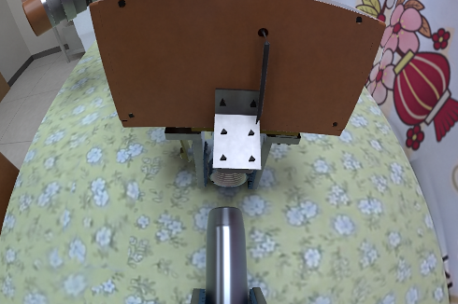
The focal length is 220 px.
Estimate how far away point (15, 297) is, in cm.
15.6
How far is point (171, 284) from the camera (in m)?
0.18
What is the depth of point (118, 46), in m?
0.10
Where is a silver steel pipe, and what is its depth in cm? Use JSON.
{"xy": [231, 293], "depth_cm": 13.8}
